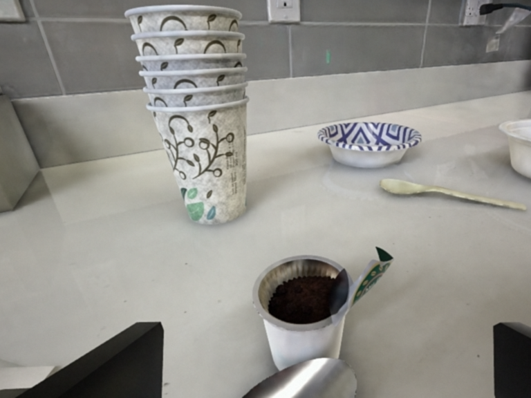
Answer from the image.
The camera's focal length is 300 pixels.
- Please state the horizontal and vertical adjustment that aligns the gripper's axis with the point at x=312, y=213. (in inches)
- right 0.4 inches, then up 1.8 inches
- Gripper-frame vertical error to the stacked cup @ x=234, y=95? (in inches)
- up 5.7 inches
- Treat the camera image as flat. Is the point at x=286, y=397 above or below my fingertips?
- below
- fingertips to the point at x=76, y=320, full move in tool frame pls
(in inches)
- left 5.8 inches, then down 1.0 inches, then forward 4.1 inches
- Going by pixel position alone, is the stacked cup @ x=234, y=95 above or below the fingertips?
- above
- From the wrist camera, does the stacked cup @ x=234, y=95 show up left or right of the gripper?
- left
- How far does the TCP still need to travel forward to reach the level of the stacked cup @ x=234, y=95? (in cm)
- 14.9 centimeters
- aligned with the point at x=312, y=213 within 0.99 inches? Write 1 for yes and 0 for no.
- 0
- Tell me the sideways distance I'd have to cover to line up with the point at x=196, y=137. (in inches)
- left 3.5 inches
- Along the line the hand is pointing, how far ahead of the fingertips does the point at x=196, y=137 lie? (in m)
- 0.149 meters
